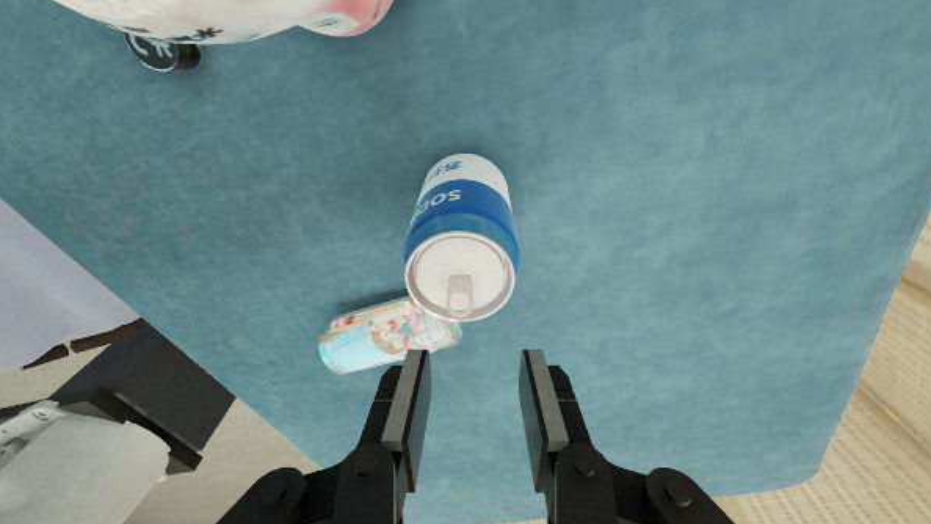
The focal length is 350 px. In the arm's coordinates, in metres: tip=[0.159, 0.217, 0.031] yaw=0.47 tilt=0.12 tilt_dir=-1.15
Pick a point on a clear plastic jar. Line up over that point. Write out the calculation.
Clear plastic jar: pixel (344, 350)
Where the gripper would land: (475, 268)
Gap right in the image ≈ -0.113 m
Gap up in the image ≈ -0.128 m
Image right, in the arm's axes = (cos(yaw), sin(yaw)) = (cos(0.47), sin(0.47)) = (0.892, 0.453)
Image up, in the arm's axes = (-sin(yaw), cos(yaw)) = (-0.453, 0.892)
Move = gap right * image right + gap up * image up = -0.113 * (0.892, 0.453) + (-0.128) * (-0.453, 0.892) = (-0.043, -0.165) m
Target = tip + move = (0.159, 0.217) + (-0.043, -0.165) = (0.116, 0.052) m
Length of the move = sqrt((-0.043)^2 + (-0.165)^2) = 0.171 m
Lined up to begin with (within 0.02 m)? 0.171 >= 0.02, so no
